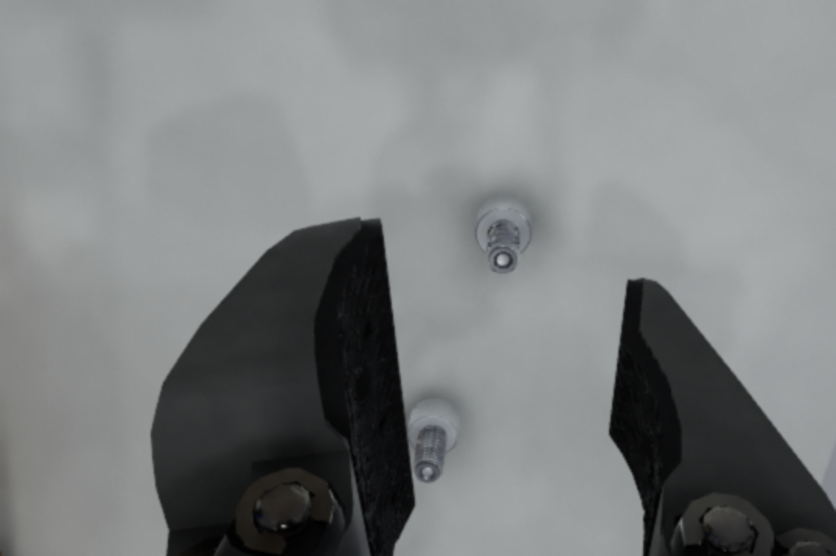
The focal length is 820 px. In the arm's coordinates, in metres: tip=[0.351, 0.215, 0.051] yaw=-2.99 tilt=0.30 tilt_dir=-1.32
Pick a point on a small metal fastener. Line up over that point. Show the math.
Small metal fastener: pixel (513, 219)
Going straight down, the gripper lands at: (506, 172)
Offset right in the image: about 0.002 m
Offset up in the image: about -0.007 m
Image right, in the arm's axes = (cos(yaw), sin(yaw)) = (cos(-2.99), sin(-2.99)) = (-0.989, -0.151)
Image up, in the arm's axes = (-sin(yaw), cos(yaw)) = (0.151, -0.989)
Move = offset right * image right + offset up * image up = 0.002 * (-0.989, -0.151) + (-0.007) * (0.151, -0.989) = (-0.003, 0.007) m
Goal = tip + move = (0.351, 0.215) + (-0.003, 0.007) = (0.348, 0.222) m
Length of the move = sqrt((-0.003)^2 + 0.007^2) = 0.008 m
Lined up to begin with (within 0.02 m)? 0.008 < 0.02, so yes
